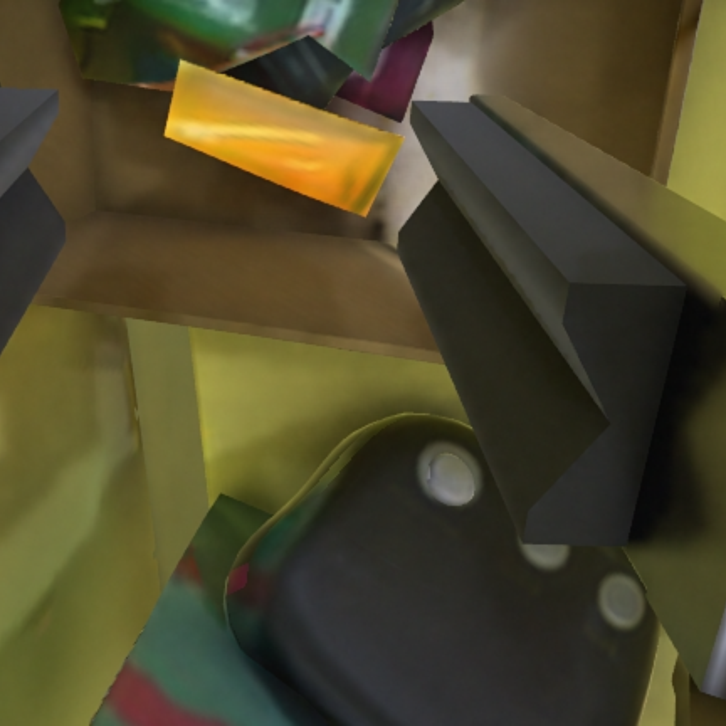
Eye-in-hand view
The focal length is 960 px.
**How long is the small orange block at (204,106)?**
about 3.8 cm

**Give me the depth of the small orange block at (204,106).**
about 16.0 cm

